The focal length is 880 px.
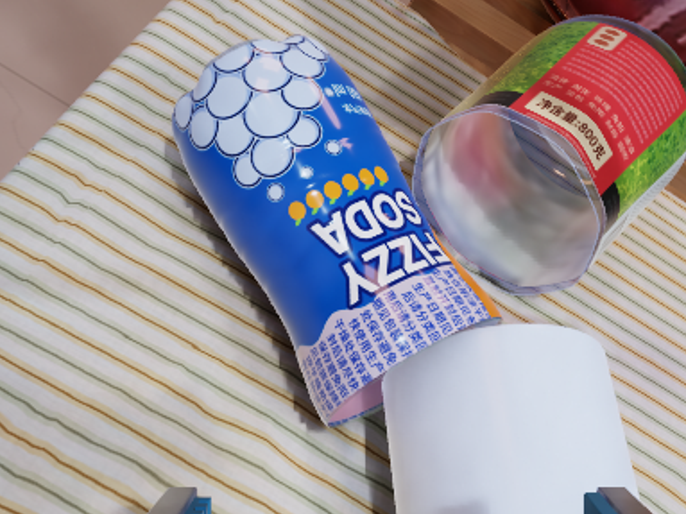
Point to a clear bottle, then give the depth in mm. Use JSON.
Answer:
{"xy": [534, 206], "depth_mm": 404}

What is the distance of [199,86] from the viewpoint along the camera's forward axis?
0.969ft

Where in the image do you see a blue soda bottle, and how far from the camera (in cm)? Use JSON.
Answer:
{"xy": [305, 147], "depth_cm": 27.9}

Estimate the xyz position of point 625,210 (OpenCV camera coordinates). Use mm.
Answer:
(108, -18, 332)

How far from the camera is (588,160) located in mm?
310

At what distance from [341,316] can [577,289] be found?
163 millimetres

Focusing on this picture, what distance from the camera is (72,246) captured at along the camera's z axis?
0.301 meters

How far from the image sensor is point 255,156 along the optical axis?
28.1 cm

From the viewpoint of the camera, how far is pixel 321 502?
29.0cm

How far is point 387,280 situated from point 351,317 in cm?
1.6

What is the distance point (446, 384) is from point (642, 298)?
0.593 feet

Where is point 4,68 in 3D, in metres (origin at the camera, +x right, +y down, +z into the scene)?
(-0.481, -0.268, 1.257)

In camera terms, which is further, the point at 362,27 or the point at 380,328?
the point at 362,27

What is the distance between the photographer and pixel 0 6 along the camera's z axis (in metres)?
1.312

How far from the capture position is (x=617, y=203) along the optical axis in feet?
1.048

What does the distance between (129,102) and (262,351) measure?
4.44 inches

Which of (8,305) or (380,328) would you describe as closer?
(380,328)

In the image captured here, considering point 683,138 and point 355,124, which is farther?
point 683,138

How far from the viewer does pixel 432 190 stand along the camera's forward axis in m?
0.370
